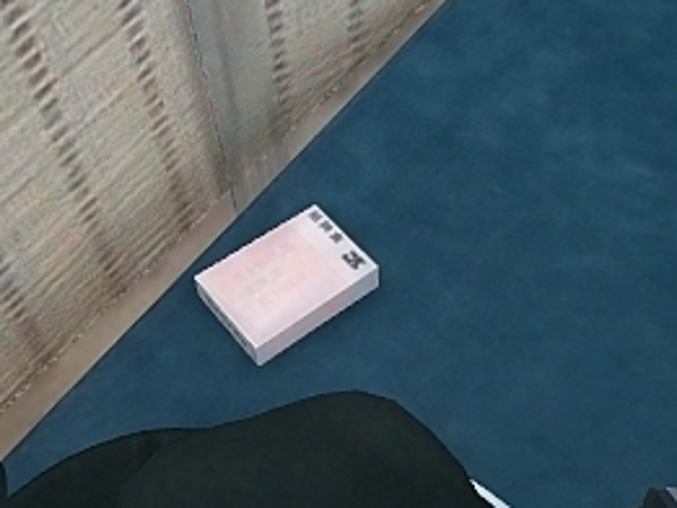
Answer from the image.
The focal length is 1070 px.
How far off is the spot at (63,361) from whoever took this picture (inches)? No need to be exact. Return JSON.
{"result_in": 29}
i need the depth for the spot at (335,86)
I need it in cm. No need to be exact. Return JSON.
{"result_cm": 77}
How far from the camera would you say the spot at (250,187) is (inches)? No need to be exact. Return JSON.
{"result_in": 30}
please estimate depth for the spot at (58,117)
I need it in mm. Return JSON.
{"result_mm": 596}
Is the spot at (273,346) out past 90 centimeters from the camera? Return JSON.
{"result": false}
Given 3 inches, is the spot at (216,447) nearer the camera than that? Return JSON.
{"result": false}
